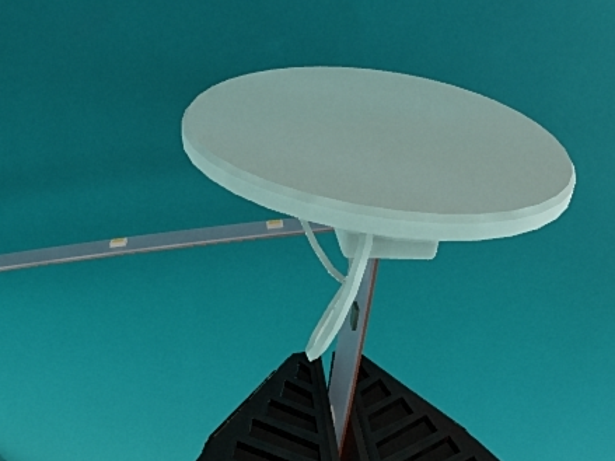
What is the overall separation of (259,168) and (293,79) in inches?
1.09

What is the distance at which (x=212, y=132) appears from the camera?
0.212 feet

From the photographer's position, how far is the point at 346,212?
54mm

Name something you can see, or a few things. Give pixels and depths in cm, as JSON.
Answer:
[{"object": "led strip", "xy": [402, 194], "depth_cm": 5.6}]

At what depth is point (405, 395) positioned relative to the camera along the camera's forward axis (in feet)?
0.307

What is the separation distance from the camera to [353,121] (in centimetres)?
7.0

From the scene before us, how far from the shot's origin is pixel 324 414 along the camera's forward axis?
89 mm

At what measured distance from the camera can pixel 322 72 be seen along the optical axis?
86mm

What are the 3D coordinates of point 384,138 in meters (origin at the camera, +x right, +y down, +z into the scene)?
(0.008, -0.009, 0.067)

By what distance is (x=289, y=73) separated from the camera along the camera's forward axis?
0.084m

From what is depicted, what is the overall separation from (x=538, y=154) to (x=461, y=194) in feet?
0.053

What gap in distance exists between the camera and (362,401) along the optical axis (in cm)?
9.2

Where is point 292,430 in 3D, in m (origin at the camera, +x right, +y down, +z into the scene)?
(-0.002, 0.026, 0.085)
